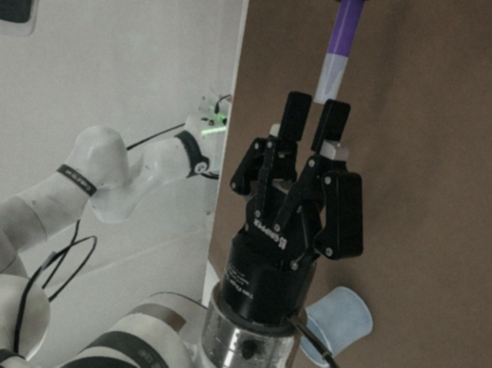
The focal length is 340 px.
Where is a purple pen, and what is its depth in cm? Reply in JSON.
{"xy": [345, 31], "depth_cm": 23.0}
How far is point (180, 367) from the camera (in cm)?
30.6
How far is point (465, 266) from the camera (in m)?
0.38
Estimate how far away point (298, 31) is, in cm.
49.2
